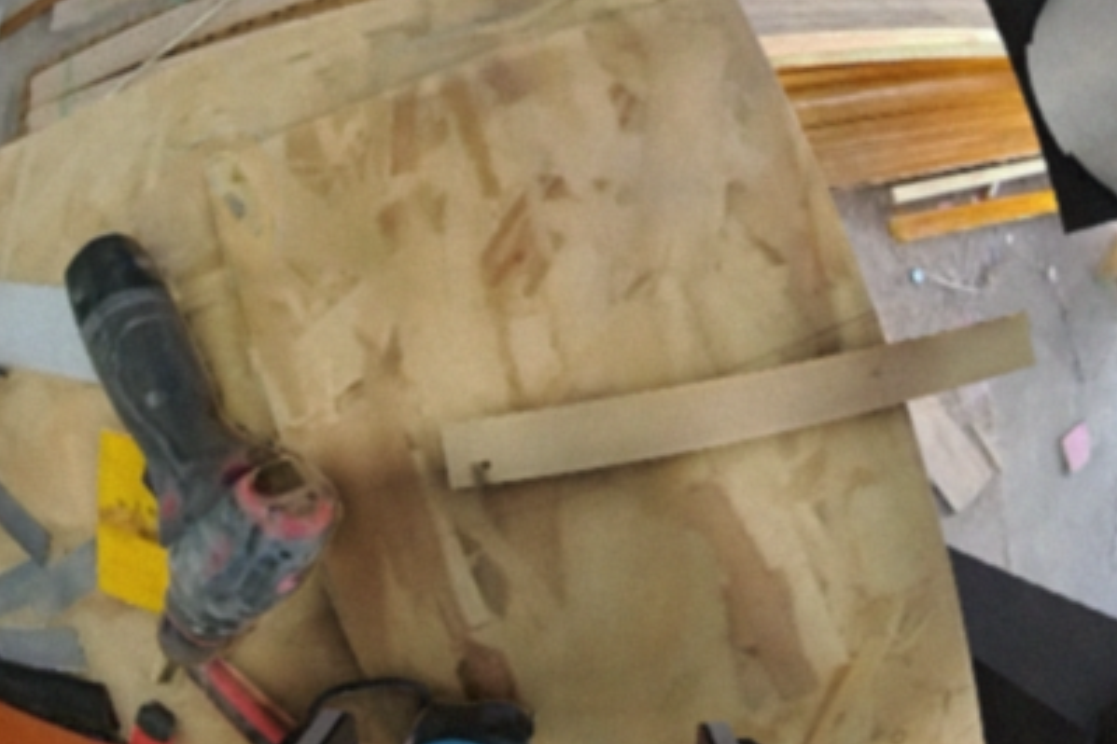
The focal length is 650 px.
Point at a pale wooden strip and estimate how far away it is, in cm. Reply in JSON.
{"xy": [597, 434], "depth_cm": 29.2}
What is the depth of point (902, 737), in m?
0.277
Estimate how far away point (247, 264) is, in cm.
31.5
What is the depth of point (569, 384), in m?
0.307
